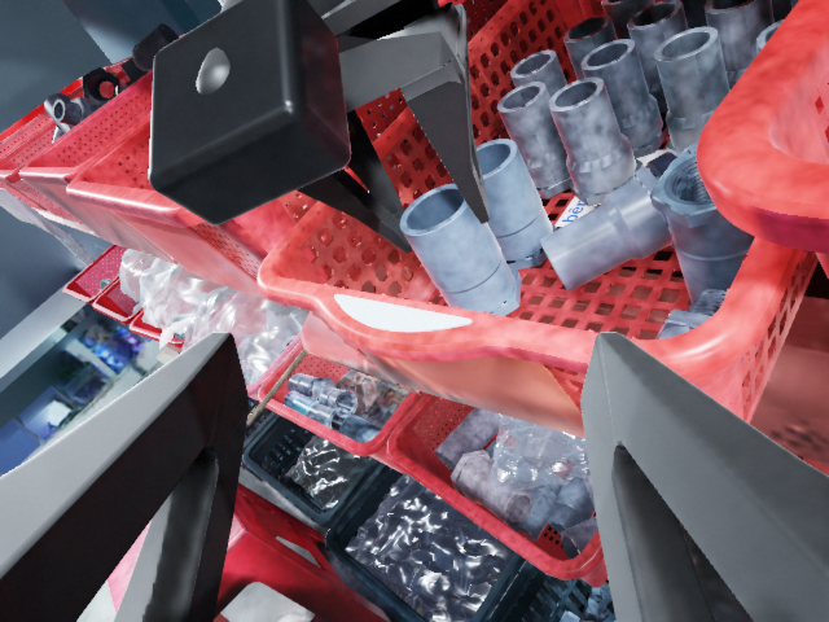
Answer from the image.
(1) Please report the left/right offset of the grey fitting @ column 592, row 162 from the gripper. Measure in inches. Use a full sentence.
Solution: To be in line with the grey fitting @ column 592, row 162, the fingertips should slide 3.5 inches to the right.
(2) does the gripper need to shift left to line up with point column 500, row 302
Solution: no
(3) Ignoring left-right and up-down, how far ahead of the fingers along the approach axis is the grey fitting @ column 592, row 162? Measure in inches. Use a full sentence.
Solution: For the fingertips to be even with the grey fitting @ column 592, row 162, the arm must advance 8.6 inches.
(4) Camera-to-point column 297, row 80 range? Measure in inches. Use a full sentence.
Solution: Relative to the camera, point column 297, row 80 sits at a depth of 4.8 inches.
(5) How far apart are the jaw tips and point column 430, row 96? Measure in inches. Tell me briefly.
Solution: Distance from the fingertips to point column 430, row 96: 5.1 inches.
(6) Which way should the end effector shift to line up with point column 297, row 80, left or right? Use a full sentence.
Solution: Horizontally, point column 297, row 80 is offset from the gripper to the left.
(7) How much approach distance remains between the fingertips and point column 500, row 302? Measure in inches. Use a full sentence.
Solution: The remaining forward travel before the fingers are even with point column 500, row 302 is 6.0 inches.
